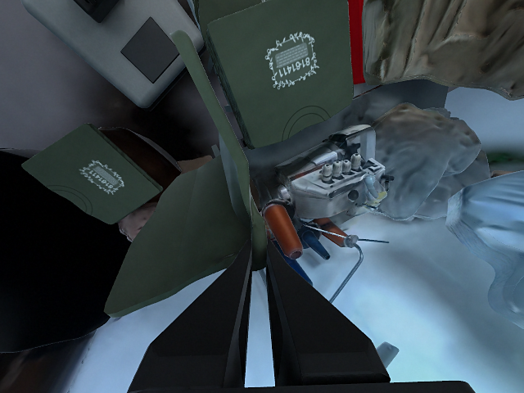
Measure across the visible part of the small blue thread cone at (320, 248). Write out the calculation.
Physical size ≈ 13.5 cm
Opposite edges: (304, 232), (329, 258)
Size in pixels = √((329 − 304)² + (258 − 232)²) = 36 px
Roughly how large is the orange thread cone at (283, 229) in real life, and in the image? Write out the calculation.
Physical size ≈ 17.6 cm
Opposite edges: (271, 205), (297, 258)
Size in pixels = √((297 − 271)² + (258 − 205)²) = 59 px
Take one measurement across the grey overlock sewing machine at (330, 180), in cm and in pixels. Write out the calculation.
Physical size ≈ 28.6 cm
Opposite edges: (284, 201), (377, 161)
Size in pixels = √((377 − 284)² + (201 − 161)²) = 101 px
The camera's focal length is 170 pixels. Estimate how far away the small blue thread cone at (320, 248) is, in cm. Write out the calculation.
Distance from the camera = focal length × physical size ÷ size in pixels = 170 × 13.5 ÷ 36 = 63.8 cm
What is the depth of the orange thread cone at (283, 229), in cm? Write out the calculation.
Distance from the camera = focal length × physical size ÷ size in pixels = 170 × 17.6 ÷ 59 = 50.7 cm
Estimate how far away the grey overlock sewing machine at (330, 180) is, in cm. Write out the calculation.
Distance from the camera = focal length × physical size ÷ size in pixels = 170 × 28.6 ÷ 101 = 48.1 cm
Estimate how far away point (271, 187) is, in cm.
58.6
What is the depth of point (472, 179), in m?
0.697
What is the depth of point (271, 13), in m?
0.308
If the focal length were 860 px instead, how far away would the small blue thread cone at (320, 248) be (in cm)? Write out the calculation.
Distance from the camera = focal length × physical size ÷ size in pixels = 860 × 13.5 ÷ 36 = 322.5 cm
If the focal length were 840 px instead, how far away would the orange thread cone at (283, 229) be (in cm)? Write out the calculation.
Distance from the camera = focal length × physical size ÷ size in pixels = 840 × 17.6 ÷ 59 = 250.6 cm
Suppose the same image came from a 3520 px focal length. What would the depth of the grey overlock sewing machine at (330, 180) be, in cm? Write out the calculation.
Distance from the camera = focal length × physical size ÷ size in pixels = 3520 × 28.6 ÷ 101 = 996.8 cm
